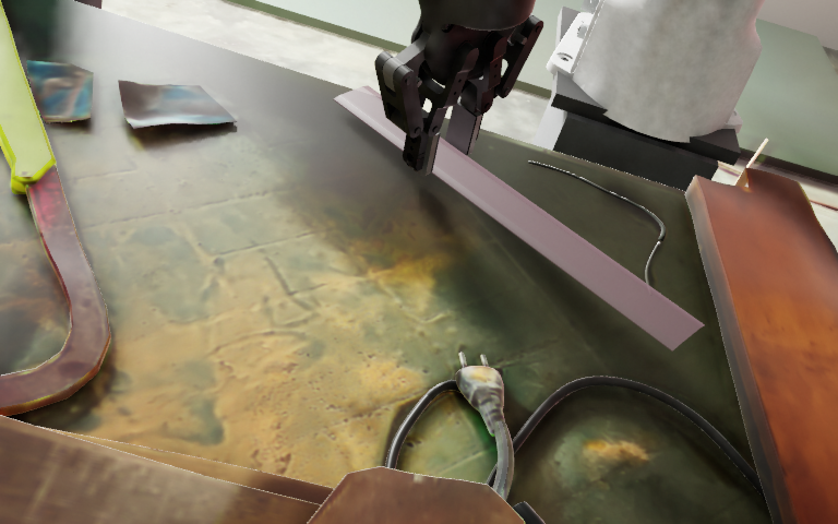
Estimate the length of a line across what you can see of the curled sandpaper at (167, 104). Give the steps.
Real size ≈ 6.9 cm
Opposite edges: (122, 104), (219, 104)
Size in the image = 219 − 122 = 97 px
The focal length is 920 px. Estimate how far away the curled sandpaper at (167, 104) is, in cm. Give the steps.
Depth = focal length × real size / size in the image = 920 × 6.9 / 97 = 65.4 cm
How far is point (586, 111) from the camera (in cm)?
79.7
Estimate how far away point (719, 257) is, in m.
0.620
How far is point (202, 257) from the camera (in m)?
0.529
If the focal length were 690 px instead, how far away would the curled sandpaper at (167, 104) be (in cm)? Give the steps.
Depth = focal length × real size / size in the image = 690 × 6.9 / 97 = 49.1 cm
